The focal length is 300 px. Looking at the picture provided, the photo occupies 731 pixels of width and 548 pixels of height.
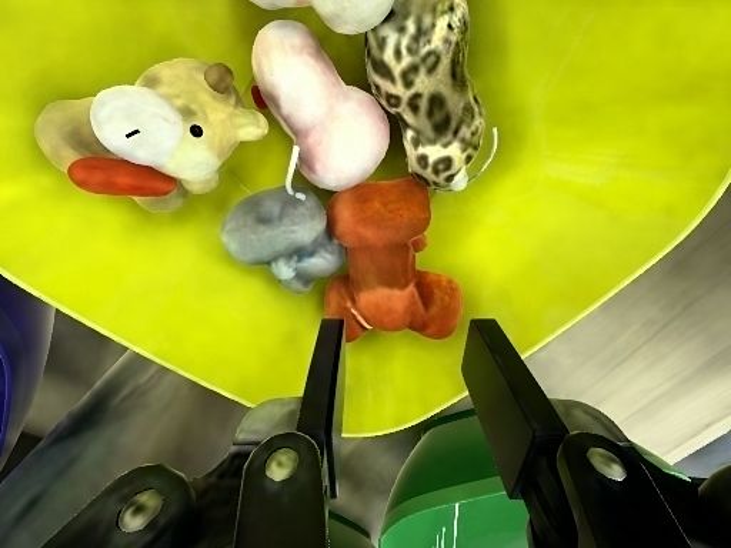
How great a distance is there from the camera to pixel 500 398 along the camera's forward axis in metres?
0.068

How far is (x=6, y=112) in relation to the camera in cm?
9.2

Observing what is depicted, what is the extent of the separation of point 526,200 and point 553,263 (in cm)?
3.3

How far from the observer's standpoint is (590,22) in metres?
0.095

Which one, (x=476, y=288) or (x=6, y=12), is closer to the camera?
(x=6, y=12)

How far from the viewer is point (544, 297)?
0.123 metres

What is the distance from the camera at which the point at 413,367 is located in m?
0.150

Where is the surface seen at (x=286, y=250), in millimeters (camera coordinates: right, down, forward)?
(-33, -10, 126)

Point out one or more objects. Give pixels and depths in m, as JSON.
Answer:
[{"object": "plush leopard", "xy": [423, 50], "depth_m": 0.100}, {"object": "plush cow", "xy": [159, 166], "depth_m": 0.094}, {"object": "grey plush animal", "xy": [290, 249], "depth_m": 0.127}, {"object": "orange-brown plush animal", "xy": [396, 294], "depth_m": 0.131}, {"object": "pale pink plush animal", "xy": [293, 74], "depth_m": 0.104}]

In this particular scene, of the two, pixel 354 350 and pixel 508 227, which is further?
pixel 354 350

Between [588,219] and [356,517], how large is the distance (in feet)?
1.249

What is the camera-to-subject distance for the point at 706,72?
8.5 cm

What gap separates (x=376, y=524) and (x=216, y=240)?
37.5 cm

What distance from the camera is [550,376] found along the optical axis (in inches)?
9.62

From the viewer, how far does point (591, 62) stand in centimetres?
10.3

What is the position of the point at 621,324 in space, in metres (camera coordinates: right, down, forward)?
(0.189, 0.037, 0.222)

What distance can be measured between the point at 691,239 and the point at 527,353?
16.9 cm
